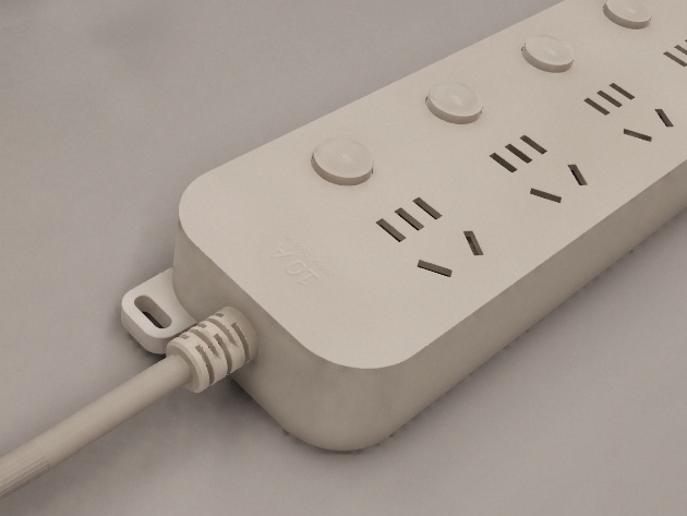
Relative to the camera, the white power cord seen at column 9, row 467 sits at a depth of 190 millimetres.
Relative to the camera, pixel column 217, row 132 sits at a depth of 295 millimetres.
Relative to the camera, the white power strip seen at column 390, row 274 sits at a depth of 224 millimetres.
